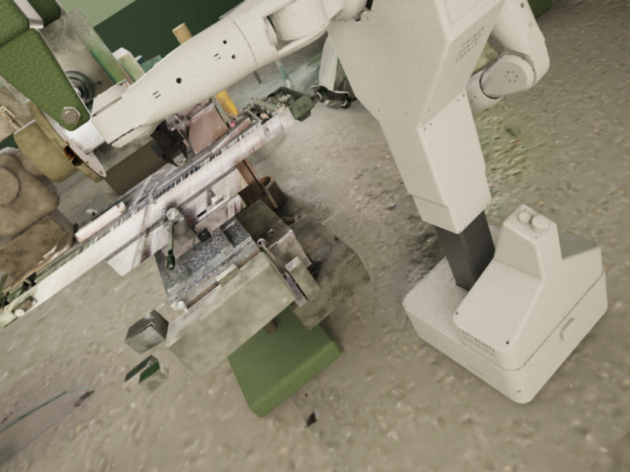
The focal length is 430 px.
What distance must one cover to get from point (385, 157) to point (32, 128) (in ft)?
6.87

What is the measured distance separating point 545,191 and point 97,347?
2791mm

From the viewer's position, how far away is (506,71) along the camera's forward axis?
114.0cm

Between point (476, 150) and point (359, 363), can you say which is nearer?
point (476, 150)

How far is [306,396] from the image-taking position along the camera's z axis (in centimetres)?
184.9

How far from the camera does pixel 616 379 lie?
1391 mm

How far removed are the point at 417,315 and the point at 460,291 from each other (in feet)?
0.58

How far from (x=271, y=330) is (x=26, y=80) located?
1.37 m

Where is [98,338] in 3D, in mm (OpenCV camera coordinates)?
(-1450, 692, 2892)

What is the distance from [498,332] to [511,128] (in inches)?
66.20

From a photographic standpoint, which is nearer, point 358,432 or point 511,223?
point 511,223

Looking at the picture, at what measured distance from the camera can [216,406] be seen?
2027 millimetres

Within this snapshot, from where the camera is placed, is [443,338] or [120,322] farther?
[120,322]

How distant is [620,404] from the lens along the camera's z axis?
1.34 meters

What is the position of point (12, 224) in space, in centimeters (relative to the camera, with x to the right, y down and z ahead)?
(-98.4, -3.7, 139.5)

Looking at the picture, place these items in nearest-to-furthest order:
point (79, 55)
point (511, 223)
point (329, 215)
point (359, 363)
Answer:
point (511, 223)
point (79, 55)
point (359, 363)
point (329, 215)

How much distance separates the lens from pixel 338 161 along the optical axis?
10.398 feet

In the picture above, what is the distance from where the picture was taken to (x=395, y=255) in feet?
7.29

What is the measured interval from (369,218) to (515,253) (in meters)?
1.34

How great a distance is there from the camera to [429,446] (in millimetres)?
1489

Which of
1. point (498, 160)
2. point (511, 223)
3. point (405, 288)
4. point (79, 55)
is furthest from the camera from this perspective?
point (498, 160)

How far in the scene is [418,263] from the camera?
2113mm

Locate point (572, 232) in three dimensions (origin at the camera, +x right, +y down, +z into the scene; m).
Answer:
(1.085, -0.013, 1.853)
